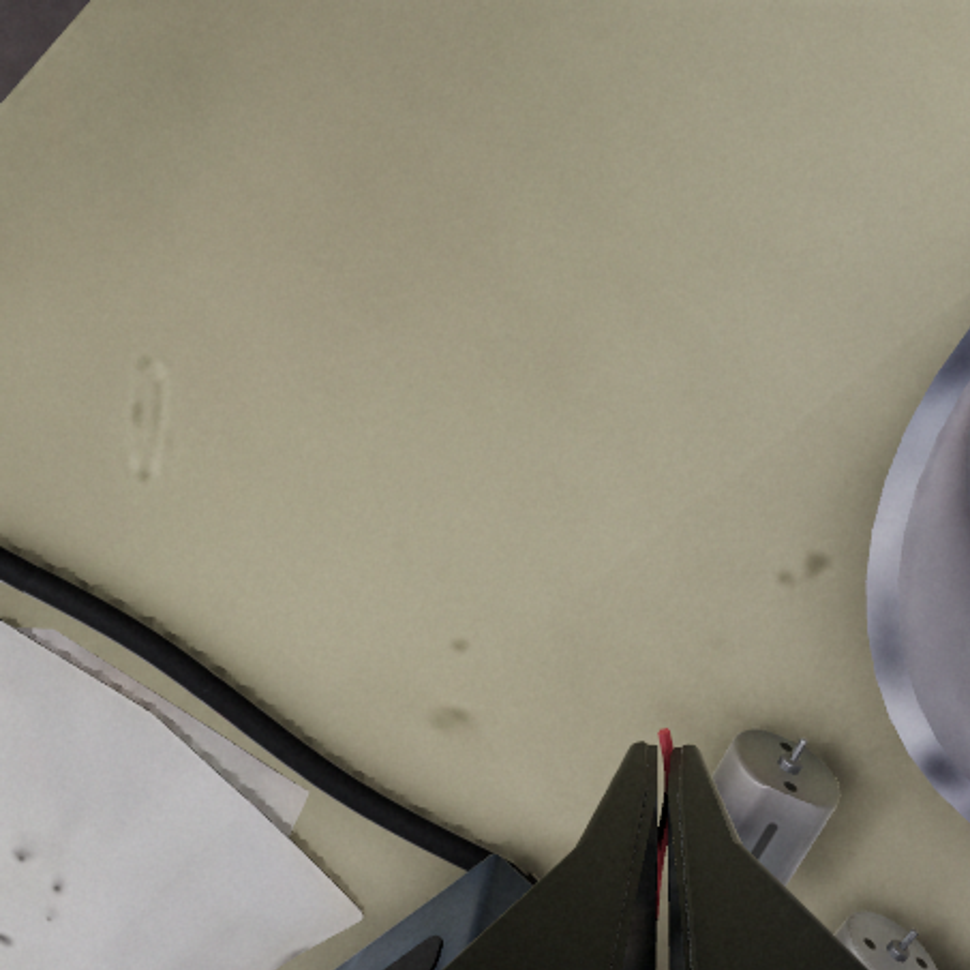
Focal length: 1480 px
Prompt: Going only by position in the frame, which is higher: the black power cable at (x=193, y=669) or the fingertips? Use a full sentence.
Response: The black power cable at (x=193, y=669) is higher in the frame.

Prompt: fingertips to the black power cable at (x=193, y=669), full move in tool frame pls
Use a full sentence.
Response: Measured from the fingertips in the gripper's frame, the black power cable at (x=193, y=669) lies 95 millimeters to the left, 18 millimeters down and 121 millimeters forward.

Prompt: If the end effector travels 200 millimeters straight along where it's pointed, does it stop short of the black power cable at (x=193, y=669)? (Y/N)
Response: N

